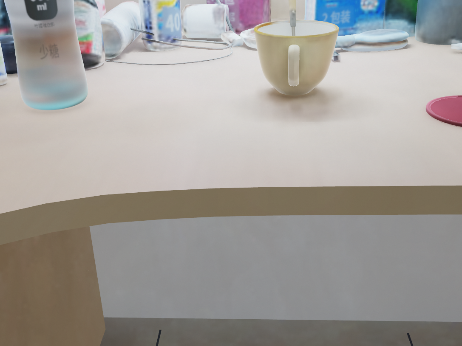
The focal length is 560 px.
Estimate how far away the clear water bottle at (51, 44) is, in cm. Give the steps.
Actual size: about 6.6 cm
Edges: (14, 50), (78, 41)
Size in the image = sqrt((78 - 14)^2 + (50 - 41)^2) = 65 px
Distance from the camera = focal length * actual size / size in the image = 560 * 6.6 / 65 = 56.9 cm
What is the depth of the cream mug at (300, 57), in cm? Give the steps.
Actual size: about 7.9 cm
Edges: (258, 57), (332, 57)
Size in the image = 332 - 258 = 74 px
Distance from the camera = focal length * actual size / size in the image = 560 * 7.9 / 74 = 59.8 cm
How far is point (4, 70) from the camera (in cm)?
69.8
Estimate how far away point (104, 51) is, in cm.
77.2
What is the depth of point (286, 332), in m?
1.370
